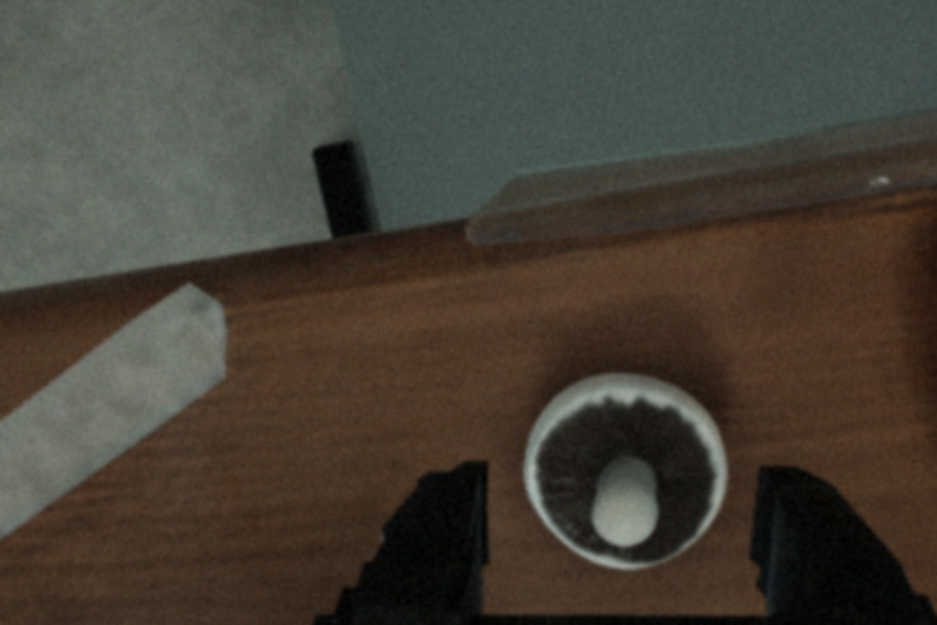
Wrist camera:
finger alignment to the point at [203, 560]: left by 10.2 cm, down by 4.1 cm
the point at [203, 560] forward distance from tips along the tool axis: 5.0 cm
